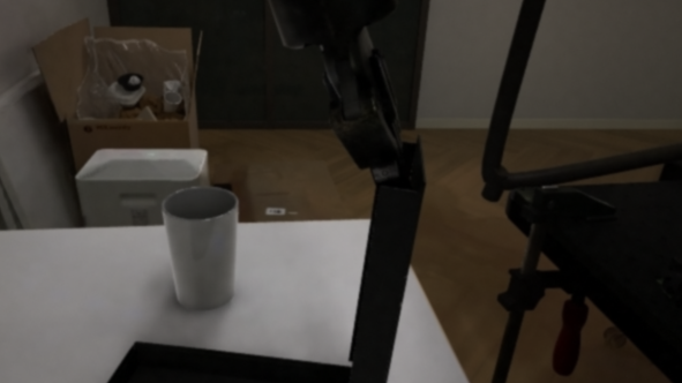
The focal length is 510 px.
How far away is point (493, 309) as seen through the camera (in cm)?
179.3

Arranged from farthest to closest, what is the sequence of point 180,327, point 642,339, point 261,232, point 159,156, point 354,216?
point 354,216
point 159,156
point 261,232
point 180,327
point 642,339

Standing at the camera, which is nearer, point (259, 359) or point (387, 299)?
point (387, 299)

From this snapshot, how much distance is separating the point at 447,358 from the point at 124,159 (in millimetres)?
1322

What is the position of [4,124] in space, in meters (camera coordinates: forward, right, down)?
(1.626, -1.063, -0.213)

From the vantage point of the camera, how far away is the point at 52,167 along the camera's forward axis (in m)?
1.903

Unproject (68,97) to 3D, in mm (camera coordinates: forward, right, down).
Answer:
(1927, -1020, -353)

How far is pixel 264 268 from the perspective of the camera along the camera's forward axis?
695 millimetres

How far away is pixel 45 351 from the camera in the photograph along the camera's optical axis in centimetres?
53.9

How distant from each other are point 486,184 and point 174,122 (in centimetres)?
158.6

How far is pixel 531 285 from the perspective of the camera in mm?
548

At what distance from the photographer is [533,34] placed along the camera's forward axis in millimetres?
569

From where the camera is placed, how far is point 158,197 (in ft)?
4.868

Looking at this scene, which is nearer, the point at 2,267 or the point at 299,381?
the point at 299,381

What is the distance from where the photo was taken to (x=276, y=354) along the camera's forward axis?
553mm

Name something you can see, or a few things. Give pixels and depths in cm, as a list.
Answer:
- brown carton (139, 89): 204.3 cm
- white mug (212, 285): 59.6 cm

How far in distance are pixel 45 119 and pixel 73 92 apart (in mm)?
153

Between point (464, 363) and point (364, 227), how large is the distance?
3.086 ft
